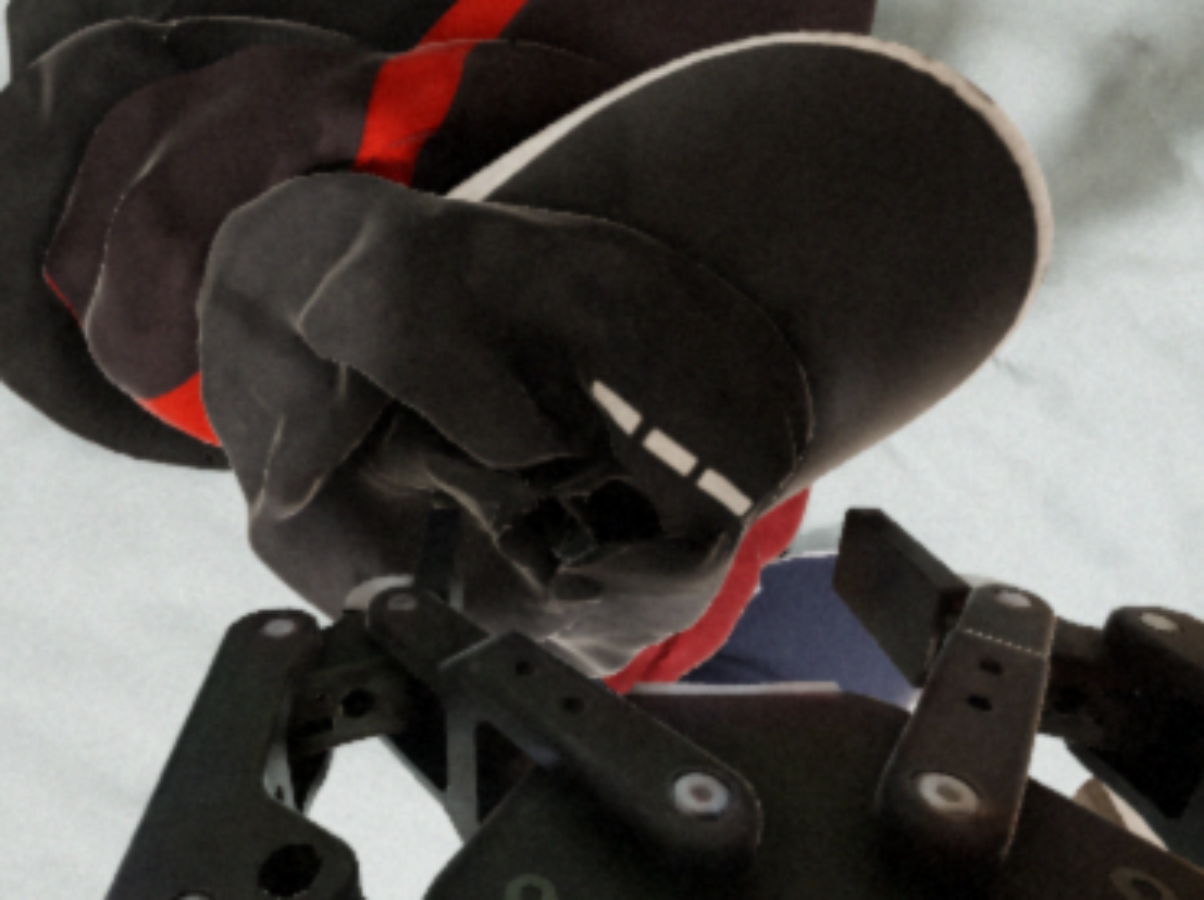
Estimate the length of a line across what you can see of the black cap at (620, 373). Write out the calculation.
Real size ~ 21.7 cm
Endpoints: (241, 493), (1050, 239)
Size in the image = sqrt((1050 - 241)**2 + (493 - 239)**2) = 848 px
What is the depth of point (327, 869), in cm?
6.8
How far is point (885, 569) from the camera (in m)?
0.138
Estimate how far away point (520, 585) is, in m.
0.214
